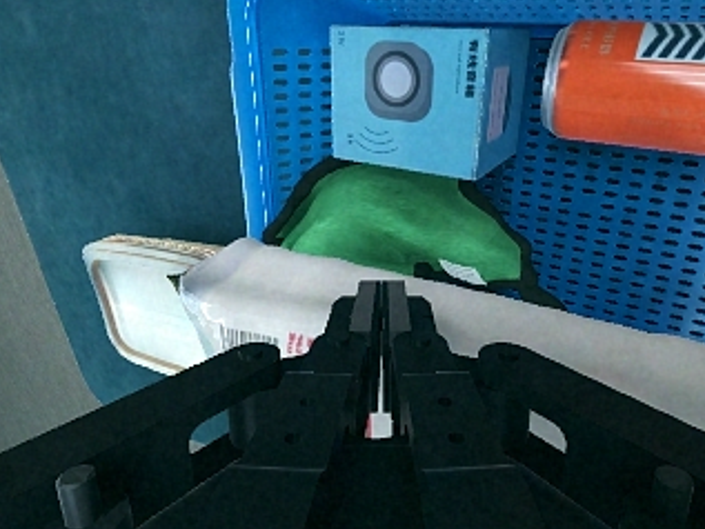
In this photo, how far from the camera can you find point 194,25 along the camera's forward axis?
0.417m

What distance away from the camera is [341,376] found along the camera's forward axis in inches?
3.61

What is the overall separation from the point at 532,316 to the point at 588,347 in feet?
0.062

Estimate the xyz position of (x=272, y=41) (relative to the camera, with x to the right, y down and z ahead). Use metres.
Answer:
(-0.041, -0.118, 0.271)

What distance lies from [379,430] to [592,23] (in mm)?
204

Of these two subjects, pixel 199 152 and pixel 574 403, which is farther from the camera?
pixel 199 152

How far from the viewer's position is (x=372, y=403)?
0.418ft

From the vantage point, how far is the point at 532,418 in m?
0.134

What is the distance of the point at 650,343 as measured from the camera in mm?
137

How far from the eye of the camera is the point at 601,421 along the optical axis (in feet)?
0.278

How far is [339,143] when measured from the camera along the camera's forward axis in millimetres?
289

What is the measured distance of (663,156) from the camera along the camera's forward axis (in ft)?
0.864

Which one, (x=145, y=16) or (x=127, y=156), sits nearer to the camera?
(x=145, y=16)

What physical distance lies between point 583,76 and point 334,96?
0.127 meters

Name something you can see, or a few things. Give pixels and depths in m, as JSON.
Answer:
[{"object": "light blue speaker box", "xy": [432, 87], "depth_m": 0.246}, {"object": "orange drink can", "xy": [626, 94], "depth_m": 0.215}]

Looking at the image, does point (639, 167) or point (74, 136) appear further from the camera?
point (74, 136)

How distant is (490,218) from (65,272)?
60.0 centimetres

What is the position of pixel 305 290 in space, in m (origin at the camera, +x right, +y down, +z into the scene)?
(-0.016, 0.009, 0.187)
